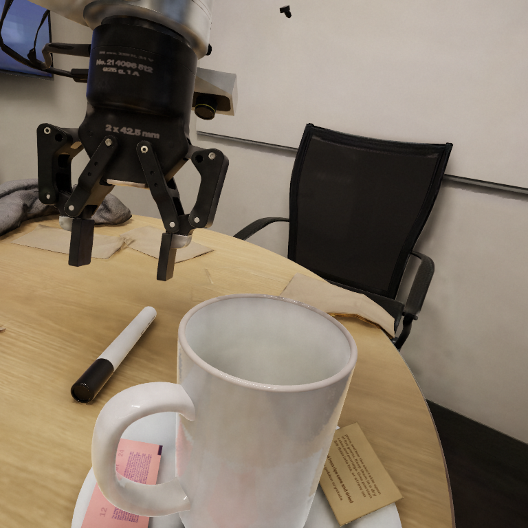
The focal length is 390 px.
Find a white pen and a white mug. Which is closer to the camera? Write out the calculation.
White pen: at (132, 333), depth ≈ 37.5 cm
White mug: at (286, 355), depth ≈ 24.7 cm
Depths: 24.7 < 37.5
Closer: white mug
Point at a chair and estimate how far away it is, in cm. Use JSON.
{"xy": [353, 215], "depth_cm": 124.4}
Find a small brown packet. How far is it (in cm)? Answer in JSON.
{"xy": [344, 469], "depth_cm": 26.2}
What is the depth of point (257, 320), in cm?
24.3
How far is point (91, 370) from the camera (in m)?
0.313
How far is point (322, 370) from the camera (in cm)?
22.9
